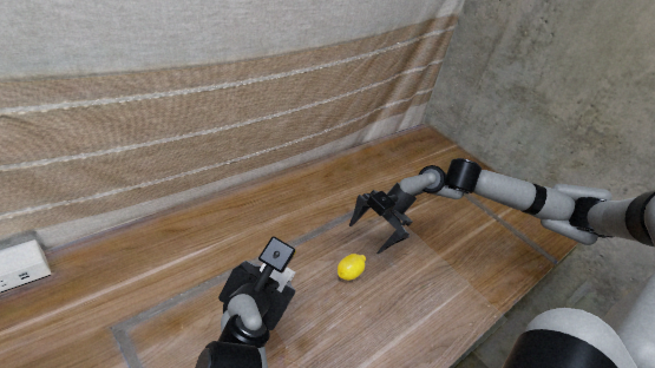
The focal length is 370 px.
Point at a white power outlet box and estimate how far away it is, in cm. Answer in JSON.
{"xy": [5, 273], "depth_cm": 72.2}
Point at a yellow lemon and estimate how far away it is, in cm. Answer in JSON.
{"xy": [351, 263], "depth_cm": 89.0}
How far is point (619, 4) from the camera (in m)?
0.969
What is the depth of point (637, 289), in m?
0.474
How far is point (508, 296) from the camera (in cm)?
98.8
